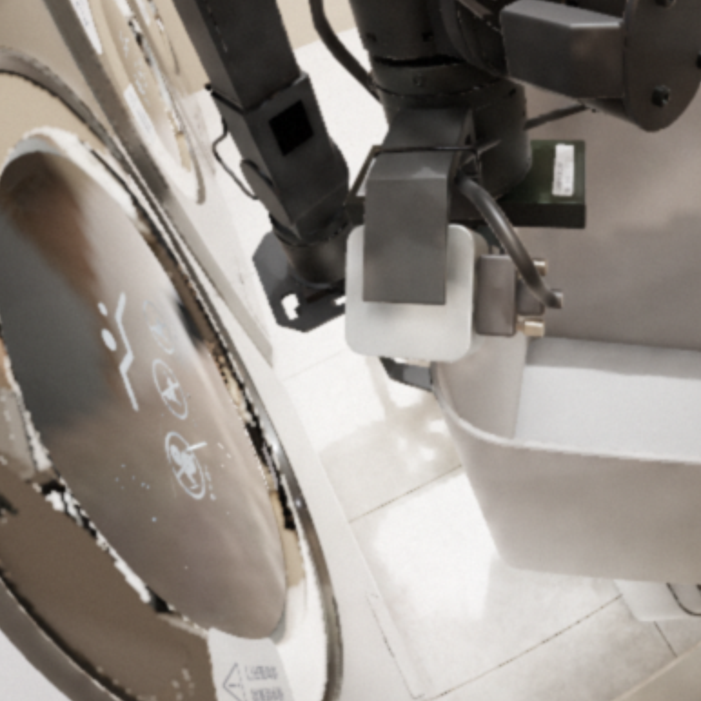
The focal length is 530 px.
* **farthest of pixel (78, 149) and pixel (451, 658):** Pixel (451, 658)
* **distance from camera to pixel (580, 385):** 46.5 cm
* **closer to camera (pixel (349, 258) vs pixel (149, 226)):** Pixel (349, 258)
